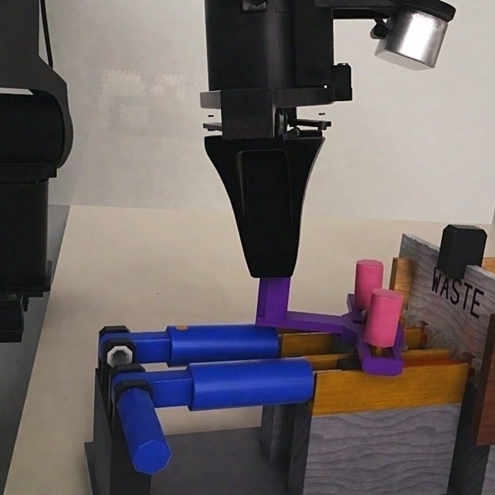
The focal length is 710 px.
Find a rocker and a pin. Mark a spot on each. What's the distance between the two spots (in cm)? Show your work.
Rocker: pixel (272, 296), depth ~ 36.4 cm
Pin: pixel (387, 314), depth ~ 33.9 cm
Offset in the image plane ~ 5.6 cm
Depth offset = 36.4 - 33.9 = 2.5 cm
Distance = sqrt(offset in the image plane**2 + depth offset**2) = sqrt(5.6**2 + 2.5**2) = 6.1 cm
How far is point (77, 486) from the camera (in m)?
0.373
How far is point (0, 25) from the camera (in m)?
0.527
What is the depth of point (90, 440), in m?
0.419
